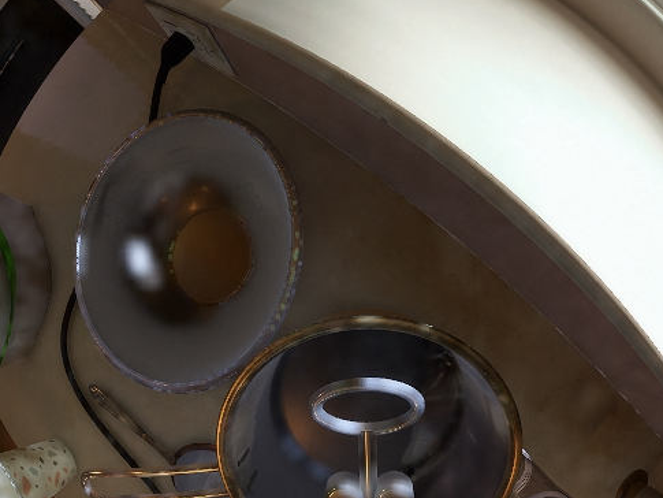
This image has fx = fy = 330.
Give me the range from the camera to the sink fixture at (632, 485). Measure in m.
0.191
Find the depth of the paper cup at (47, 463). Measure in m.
0.235
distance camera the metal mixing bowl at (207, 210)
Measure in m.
0.285
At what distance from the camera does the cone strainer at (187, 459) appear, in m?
0.242
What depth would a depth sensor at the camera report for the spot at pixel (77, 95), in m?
0.338
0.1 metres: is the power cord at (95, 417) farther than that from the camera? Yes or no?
yes
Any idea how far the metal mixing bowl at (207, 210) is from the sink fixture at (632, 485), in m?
0.547
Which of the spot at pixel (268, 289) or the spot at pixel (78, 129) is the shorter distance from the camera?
spot at pixel (268, 289)
